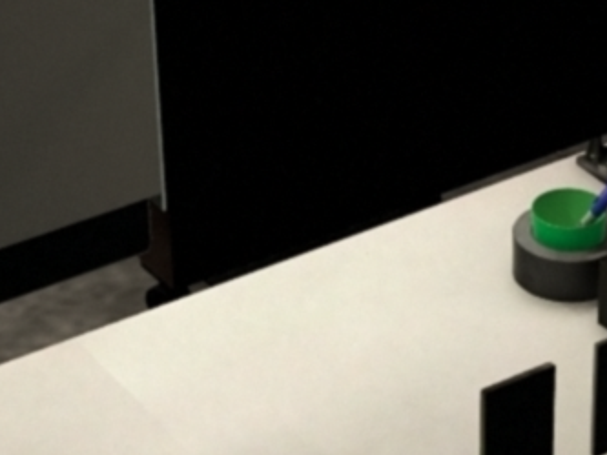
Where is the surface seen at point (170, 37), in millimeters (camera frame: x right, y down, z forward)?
(-86, -124, 1733)

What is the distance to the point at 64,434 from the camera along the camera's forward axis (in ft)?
8.31

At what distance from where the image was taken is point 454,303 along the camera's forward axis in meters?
2.70

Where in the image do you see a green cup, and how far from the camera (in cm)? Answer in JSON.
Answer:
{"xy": [575, 204], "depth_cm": 273.7}

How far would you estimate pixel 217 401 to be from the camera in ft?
8.43

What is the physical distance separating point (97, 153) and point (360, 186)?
0.736 ft

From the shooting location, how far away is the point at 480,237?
2803 millimetres

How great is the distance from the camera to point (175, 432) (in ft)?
8.30

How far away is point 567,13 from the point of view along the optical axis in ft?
6.30

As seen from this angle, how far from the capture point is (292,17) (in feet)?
5.84

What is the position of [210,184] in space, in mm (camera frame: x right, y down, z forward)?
(-63, -29, 1808)

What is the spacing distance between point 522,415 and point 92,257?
466 mm

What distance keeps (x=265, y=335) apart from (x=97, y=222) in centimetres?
90.3

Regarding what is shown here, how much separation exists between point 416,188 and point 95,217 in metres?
0.26

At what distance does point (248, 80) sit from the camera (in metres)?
1.79
